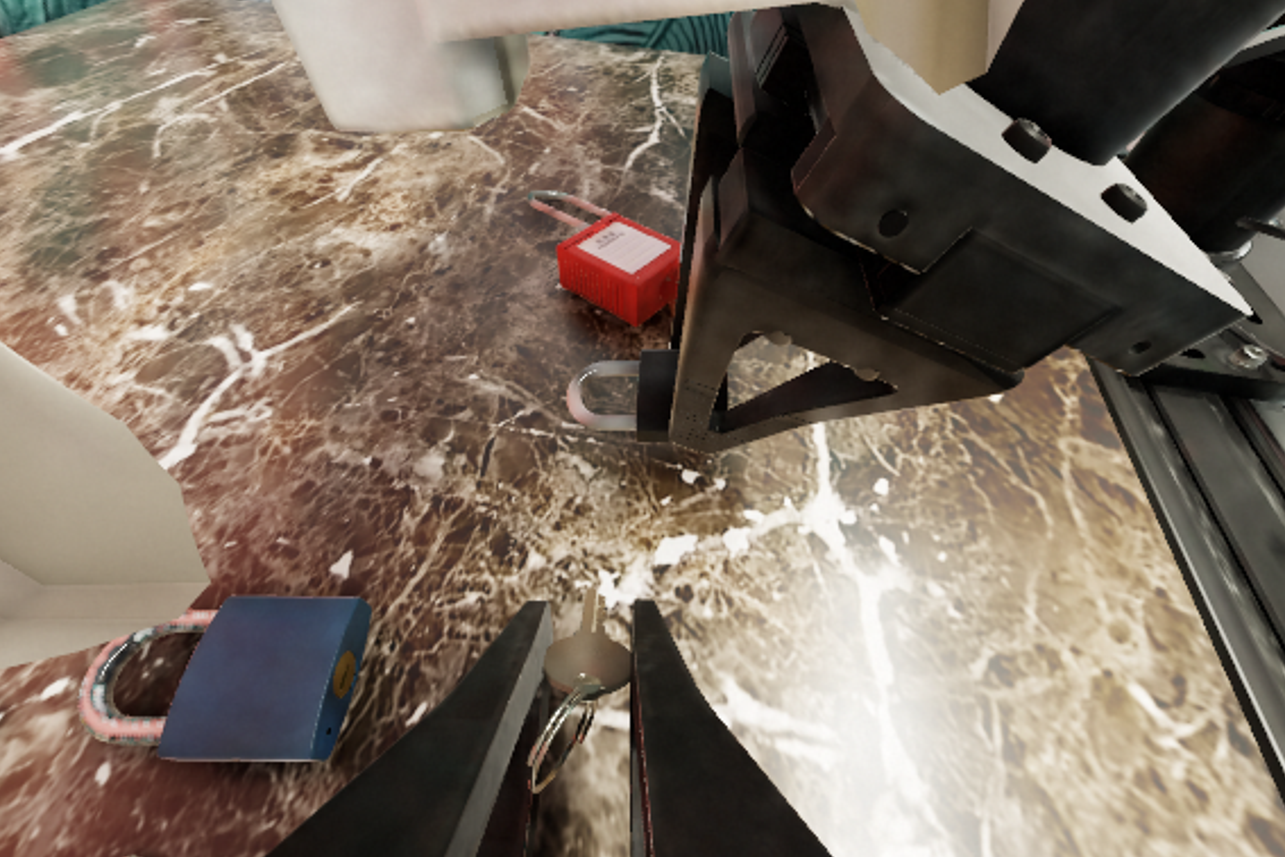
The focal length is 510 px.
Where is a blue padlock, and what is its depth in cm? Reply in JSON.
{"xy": [261, 656], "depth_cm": 12.3}
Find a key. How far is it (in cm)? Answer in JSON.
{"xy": [606, 676], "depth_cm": 9.1}
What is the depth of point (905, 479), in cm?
17.9
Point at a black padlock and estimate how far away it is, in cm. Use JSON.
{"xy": [653, 368], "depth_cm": 16.1}
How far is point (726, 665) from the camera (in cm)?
14.1
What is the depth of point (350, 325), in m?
0.213
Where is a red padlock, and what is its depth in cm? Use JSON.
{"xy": [615, 252], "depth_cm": 21.3}
